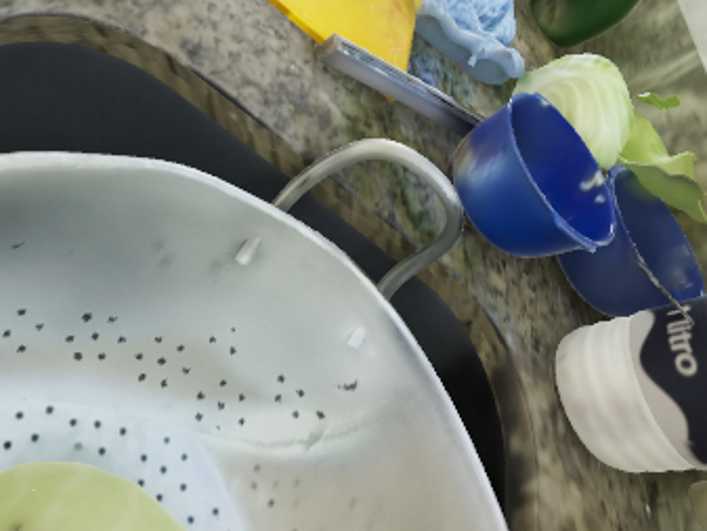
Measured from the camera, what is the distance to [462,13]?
1.534 feet

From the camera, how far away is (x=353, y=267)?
0.322 metres

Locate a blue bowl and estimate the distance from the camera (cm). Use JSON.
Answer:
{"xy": [538, 198], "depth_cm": 35.6}

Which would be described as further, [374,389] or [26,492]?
[374,389]

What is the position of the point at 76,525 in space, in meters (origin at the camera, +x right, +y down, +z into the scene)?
(-0.110, 0.102, 0.218)

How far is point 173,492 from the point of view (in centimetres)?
33.8

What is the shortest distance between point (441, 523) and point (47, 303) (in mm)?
240

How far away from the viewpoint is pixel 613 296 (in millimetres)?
445

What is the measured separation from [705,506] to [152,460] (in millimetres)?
262

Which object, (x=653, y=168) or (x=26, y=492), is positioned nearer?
(x=26, y=492)

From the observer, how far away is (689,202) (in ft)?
1.536

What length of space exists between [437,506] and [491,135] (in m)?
0.219

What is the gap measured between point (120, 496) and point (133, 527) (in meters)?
0.016

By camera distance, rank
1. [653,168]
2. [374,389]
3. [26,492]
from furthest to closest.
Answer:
[653,168] → [374,389] → [26,492]

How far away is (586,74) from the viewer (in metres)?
0.469

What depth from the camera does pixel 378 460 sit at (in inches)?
13.88

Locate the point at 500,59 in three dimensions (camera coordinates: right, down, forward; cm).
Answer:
(11.7, -17.4, 47.7)

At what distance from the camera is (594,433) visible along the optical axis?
1.254ft
